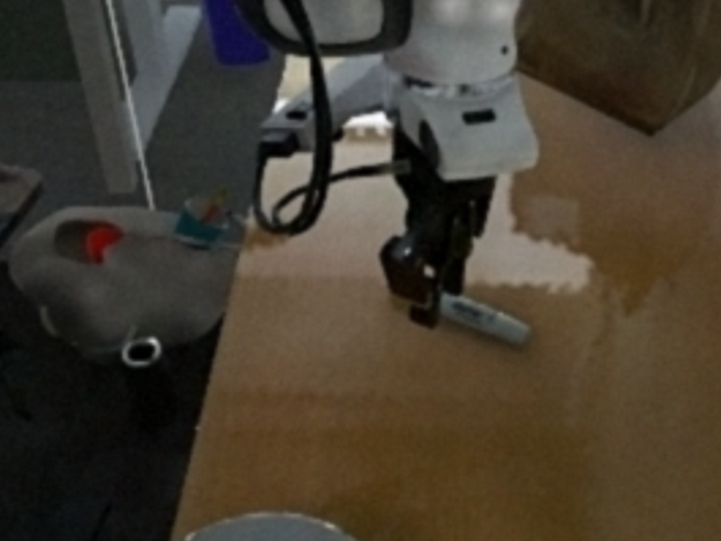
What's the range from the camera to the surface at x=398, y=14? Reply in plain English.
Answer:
The distance from the camera to the surface at x=398, y=14 is 2.0 feet.
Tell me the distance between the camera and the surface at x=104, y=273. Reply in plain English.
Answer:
The image puts the surface at x=104, y=273 at a depth of 6.4 feet.
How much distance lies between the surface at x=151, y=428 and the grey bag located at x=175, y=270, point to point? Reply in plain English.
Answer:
The Euclidean distance from the surface at x=151, y=428 to the grey bag located at x=175, y=270 measures 0.9 feet.
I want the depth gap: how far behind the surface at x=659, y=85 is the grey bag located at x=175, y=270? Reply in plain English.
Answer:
The range offset of the grey bag located at x=175, y=270 beyond the surface at x=659, y=85 is 2.9 feet.
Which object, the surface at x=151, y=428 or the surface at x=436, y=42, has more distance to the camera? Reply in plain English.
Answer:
Of the two, the surface at x=151, y=428 and the surface at x=436, y=42, the farther is the surface at x=151, y=428.
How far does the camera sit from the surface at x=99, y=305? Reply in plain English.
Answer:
The surface at x=99, y=305 sits 6.4 feet from the camera.
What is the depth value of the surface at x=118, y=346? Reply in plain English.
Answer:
The camera sees the surface at x=118, y=346 at a depth of 6.3 feet.
